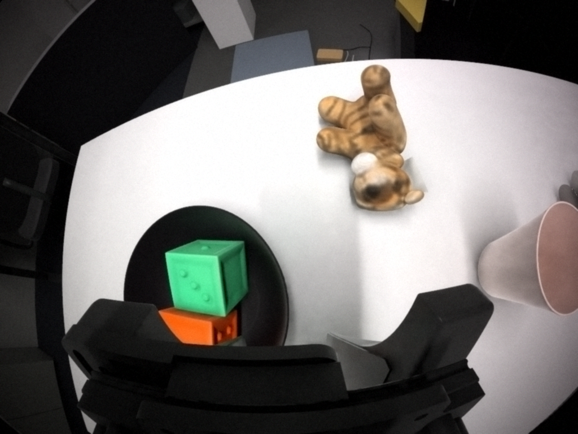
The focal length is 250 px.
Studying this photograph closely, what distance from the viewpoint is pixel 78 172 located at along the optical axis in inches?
14.69

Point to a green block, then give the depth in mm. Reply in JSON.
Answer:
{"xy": [213, 281], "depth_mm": 188}

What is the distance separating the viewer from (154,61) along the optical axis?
1.341 meters

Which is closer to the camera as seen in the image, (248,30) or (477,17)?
(477,17)

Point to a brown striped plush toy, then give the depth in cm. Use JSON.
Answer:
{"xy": [384, 176], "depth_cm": 19.8}

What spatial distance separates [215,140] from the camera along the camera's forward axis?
1.002ft

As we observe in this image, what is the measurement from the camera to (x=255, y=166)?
283 mm

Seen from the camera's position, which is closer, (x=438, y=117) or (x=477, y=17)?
(x=438, y=117)

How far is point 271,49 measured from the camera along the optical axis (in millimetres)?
1301

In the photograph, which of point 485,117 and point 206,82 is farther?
point 206,82

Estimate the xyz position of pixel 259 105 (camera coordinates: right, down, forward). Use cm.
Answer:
(-3.9, -14.8, 30.6)

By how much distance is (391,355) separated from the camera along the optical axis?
0.063 m

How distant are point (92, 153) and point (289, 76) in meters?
0.402

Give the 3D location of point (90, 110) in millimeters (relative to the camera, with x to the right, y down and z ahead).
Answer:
(-1322, -707, 1165)

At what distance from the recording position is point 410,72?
10.85 inches

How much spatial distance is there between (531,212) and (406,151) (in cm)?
18.5

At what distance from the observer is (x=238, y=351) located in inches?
1.48

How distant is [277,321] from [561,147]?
0.471m

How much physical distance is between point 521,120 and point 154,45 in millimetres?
1931
